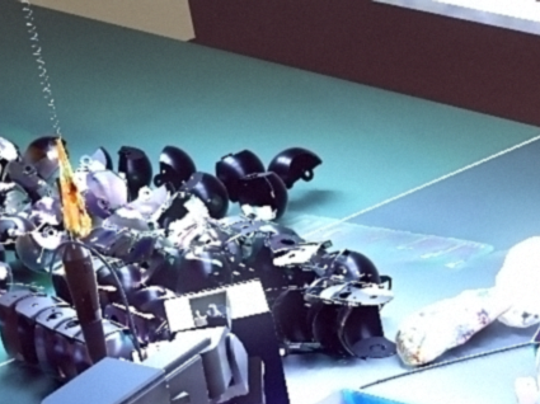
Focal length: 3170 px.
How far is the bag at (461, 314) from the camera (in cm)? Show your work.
Real size ≈ 17.2 cm
Edge pixels: (396, 350), (508, 289)
Size in the image = sqrt((508 - 396)^2 + (350 - 289)^2) = 128 px
Depth = focal length * real size / size in the image = 3170 * 17.2 / 128 = 426.0 cm
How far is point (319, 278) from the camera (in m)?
4.26
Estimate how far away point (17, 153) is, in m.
5.12
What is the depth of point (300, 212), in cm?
482.0
